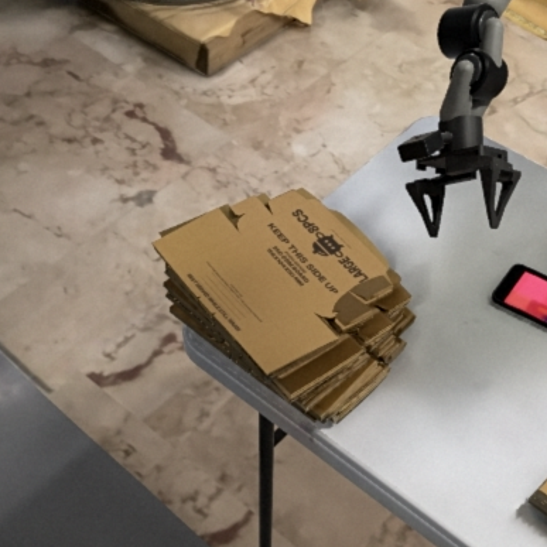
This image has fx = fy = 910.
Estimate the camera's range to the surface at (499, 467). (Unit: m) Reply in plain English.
The range from the camera to the surface at (499, 467) is 1.12 m.
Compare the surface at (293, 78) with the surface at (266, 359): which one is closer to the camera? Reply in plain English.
Checking the surface at (293, 78) against the surface at (266, 359), the one with less depth is the surface at (266, 359).
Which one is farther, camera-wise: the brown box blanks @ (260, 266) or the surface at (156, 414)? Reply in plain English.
Measured from the camera, the farther of the brown box blanks @ (260, 266) and the surface at (156, 414) is the surface at (156, 414).
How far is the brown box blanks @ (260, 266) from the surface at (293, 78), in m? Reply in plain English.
distance from the brown box blanks @ (260, 266) to the surface at (293, 78) is roughly 1.80 m
